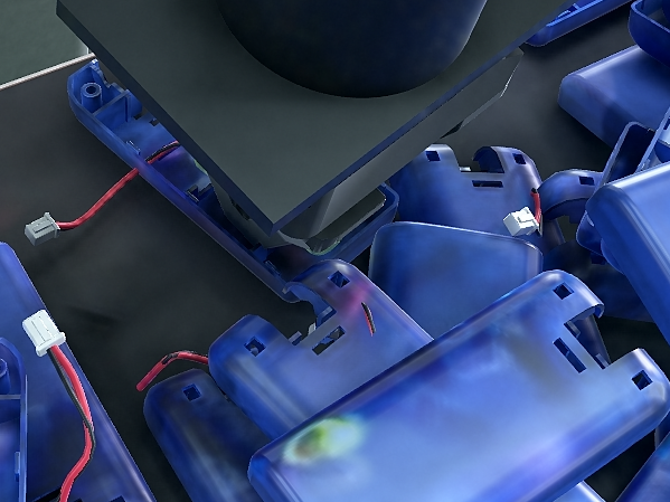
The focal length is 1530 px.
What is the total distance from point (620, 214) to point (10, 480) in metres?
0.14

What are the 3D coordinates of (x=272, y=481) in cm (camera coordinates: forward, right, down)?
(30.8, -1.3, 4.6)

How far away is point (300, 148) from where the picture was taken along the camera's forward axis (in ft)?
0.99

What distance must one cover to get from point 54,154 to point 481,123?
0.402 ft

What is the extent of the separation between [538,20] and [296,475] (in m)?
0.11

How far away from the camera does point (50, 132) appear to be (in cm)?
42.2

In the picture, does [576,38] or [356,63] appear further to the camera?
[576,38]

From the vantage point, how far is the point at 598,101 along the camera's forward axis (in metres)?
0.43

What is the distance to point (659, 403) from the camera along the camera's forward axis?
12.98 inches

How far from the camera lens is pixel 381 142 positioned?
0.31 meters

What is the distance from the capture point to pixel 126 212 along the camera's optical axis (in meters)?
0.41

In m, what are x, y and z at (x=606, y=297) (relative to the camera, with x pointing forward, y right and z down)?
(0.385, 0.069, 0.012)

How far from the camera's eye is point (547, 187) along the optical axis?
40.5 cm

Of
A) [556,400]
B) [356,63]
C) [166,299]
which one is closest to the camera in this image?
[356,63]

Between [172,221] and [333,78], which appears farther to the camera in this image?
[172,221]

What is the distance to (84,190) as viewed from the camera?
16.18 inches

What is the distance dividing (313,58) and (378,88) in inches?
0.64
